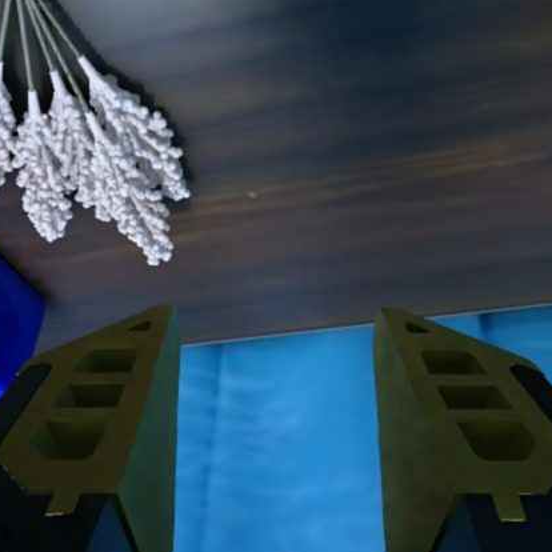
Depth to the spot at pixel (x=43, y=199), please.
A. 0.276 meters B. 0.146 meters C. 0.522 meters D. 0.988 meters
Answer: A
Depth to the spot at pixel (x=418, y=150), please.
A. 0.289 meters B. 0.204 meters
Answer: A
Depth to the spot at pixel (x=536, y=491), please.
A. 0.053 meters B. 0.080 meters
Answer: B
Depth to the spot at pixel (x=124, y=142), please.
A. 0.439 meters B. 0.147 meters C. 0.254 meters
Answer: C
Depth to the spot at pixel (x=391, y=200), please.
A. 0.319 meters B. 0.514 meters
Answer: A
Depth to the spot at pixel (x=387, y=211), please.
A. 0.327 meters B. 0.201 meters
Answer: A
